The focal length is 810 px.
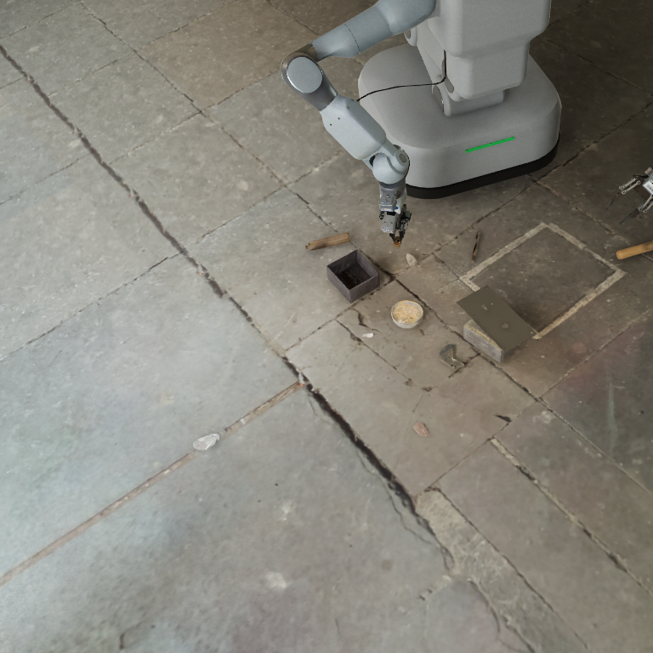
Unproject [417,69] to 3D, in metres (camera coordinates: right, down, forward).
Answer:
(0.302, -0.857, 2.683)

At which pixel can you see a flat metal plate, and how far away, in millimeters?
(484, 316), 2265 millimeters

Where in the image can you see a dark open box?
(363, 273)

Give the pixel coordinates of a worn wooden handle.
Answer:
(329,241)

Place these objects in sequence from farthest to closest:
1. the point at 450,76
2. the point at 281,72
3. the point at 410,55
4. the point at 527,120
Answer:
the point at 410,55, the point at 527,120, the point at 450,76, the point at 281,72

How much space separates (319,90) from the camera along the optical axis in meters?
2.068

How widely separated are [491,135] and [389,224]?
464 mm

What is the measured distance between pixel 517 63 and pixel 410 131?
15.57 inches

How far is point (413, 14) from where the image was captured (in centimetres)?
204.4

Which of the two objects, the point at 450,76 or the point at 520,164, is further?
the point at 520,164

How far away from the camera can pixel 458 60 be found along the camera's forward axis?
222.0 cm

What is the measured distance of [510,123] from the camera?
2.477 m

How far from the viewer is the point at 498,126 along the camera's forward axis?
2.475m

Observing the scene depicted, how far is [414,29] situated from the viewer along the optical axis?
2.607m

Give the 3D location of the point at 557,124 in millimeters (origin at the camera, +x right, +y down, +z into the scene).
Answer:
(731, -640, 2550)

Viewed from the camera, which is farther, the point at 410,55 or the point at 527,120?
the point at 410,55

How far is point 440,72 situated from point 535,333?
0.906 meters

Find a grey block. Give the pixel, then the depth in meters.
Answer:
[484, 339], 2.219 meters

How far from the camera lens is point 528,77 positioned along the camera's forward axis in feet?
8.476

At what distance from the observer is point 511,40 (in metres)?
2.162

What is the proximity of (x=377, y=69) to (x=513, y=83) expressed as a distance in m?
0.585
